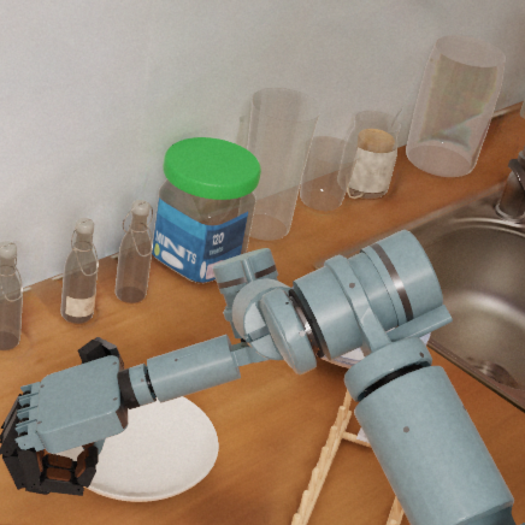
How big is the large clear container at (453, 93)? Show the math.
Physical span ≈ 24.4 cm
Edge pixels: (437, 175), (473, 37)
Apparent span = √((473 - 437)² + (175 - 37)²) = 143 px
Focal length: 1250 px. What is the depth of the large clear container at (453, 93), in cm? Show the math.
Distance = focal length · physical span / apparent span = 1250 · 24.4 / 143 = 213.3 cm
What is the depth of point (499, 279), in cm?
211.4
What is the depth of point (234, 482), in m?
1.49
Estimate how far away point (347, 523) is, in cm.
146.7
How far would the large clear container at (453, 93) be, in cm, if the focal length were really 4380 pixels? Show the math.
Distance = focal length · physical span / apparent span = 4380 · 24.4 / 143 = 747.4 cm
